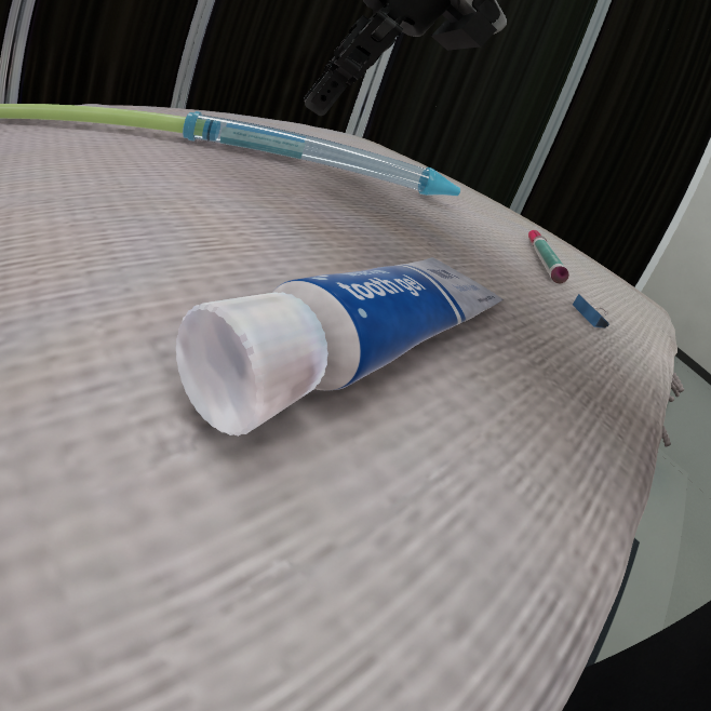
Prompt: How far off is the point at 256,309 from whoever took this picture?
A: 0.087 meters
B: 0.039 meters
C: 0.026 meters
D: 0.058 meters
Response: A

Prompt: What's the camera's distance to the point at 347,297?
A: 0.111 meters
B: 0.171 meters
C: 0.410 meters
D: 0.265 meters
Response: A

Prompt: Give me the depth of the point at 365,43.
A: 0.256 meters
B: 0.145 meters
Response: A

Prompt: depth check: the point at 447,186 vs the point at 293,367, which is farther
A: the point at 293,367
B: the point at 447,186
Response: B

